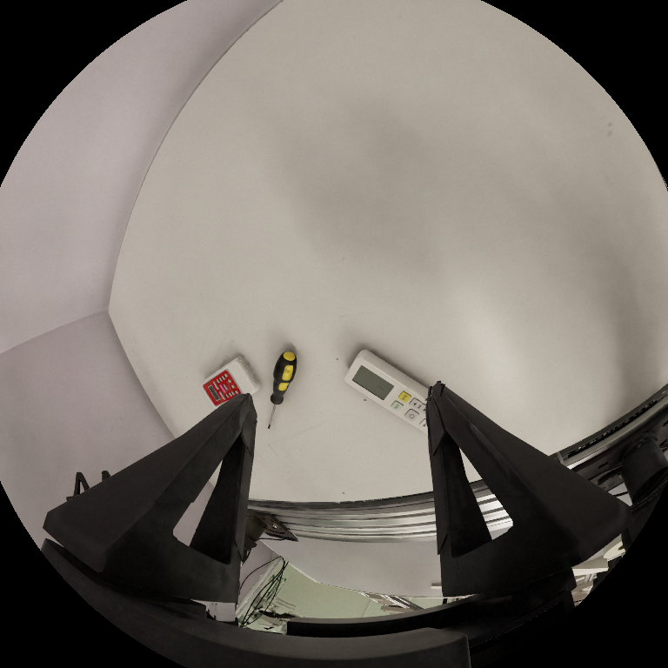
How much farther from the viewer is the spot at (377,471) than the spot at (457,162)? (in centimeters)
14.9cm
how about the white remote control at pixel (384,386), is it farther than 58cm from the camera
No
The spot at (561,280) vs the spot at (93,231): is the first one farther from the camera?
No
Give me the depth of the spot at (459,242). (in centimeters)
18.2cm
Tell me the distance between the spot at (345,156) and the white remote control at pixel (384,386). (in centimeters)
22.3cm
